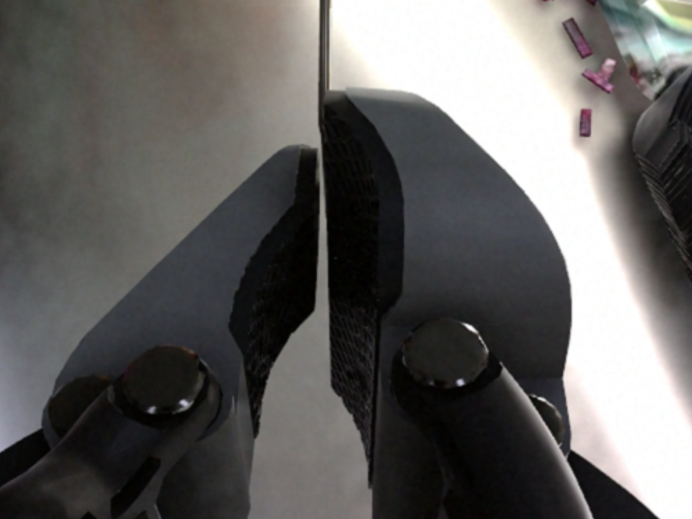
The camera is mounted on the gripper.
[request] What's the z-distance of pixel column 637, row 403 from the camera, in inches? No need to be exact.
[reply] 16 in
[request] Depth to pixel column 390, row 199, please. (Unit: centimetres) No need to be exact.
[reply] 8 cm
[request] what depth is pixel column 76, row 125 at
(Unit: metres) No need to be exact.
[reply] 0.35 m
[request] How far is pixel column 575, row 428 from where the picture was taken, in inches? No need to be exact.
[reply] 15 in
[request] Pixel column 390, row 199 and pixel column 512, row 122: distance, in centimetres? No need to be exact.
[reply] 39 cm
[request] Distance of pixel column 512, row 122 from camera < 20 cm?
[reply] No
